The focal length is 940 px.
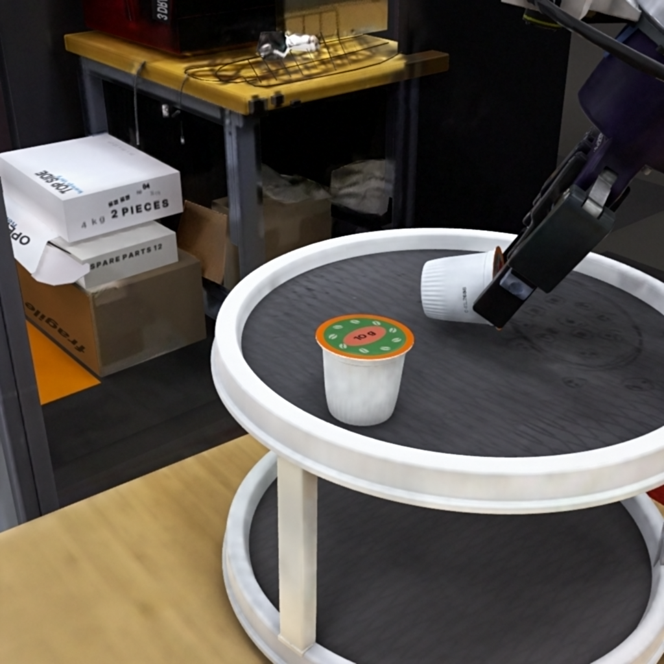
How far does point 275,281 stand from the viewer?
0.632 metres

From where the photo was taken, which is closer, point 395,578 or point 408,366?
point 408,366

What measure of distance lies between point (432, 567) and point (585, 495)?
0.645 ft

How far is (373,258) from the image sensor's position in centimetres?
67.6

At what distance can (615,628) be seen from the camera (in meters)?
0.575

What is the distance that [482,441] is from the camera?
476mm

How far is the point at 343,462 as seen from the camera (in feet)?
1.501

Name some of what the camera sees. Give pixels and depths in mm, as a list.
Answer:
- upright coffee pod (355, 352): 465 mm

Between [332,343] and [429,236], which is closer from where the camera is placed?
[332,343]

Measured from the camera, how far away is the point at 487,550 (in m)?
0.635

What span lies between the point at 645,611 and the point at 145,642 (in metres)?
0.313

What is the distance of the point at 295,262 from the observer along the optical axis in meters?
0.647

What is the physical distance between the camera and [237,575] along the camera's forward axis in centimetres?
59.5

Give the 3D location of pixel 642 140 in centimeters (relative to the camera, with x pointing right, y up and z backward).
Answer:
(15.4, 9.5, -46.6)

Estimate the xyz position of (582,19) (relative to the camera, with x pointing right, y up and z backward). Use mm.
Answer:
(248, 309, -929)

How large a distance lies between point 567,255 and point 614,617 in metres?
0.246

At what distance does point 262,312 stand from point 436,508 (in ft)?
0.668

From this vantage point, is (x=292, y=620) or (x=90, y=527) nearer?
(x=292, y=620)
